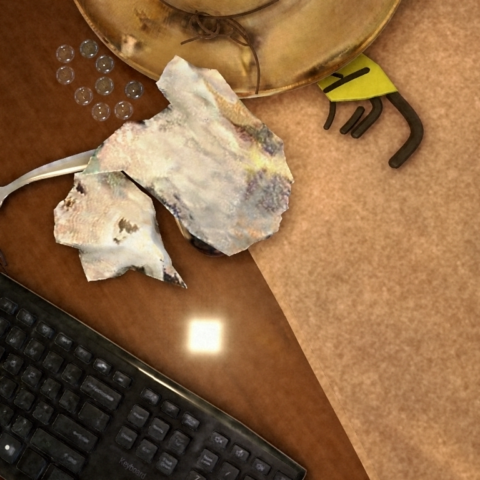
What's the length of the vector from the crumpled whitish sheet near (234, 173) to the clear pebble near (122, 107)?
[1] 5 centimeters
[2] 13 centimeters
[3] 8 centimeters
2
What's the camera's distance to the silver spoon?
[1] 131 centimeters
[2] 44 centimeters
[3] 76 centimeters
3
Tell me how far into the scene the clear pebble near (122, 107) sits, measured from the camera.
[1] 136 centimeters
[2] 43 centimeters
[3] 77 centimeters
3
